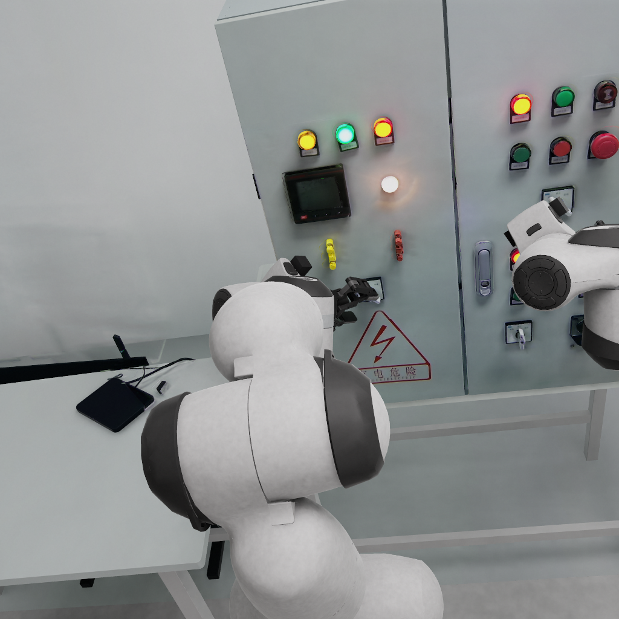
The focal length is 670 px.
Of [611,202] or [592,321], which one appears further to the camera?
[611,202]

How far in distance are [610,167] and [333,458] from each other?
819 millimetres

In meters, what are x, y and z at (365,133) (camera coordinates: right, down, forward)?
(0.090, -0.285, 1.077)

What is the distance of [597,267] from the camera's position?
0.798 metres

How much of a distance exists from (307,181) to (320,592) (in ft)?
2.368

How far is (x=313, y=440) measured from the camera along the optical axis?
534mm

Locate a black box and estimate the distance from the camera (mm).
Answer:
(110, 414), 1655 mm

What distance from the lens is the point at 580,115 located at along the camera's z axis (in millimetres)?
1046

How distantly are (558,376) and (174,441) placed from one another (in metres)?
1.065

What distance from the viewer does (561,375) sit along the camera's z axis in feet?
4.600

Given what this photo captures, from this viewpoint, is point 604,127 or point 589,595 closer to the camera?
point 604,127

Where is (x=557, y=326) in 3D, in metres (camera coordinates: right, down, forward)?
(0.490, 0.034, 1.318)

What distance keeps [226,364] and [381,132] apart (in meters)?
0.589

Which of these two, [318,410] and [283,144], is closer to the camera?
[318,410]

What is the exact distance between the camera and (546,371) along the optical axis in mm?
1396

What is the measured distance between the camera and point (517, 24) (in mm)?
964

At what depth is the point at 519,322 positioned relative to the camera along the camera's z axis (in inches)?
51.58

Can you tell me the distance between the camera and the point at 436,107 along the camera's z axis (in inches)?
41.19
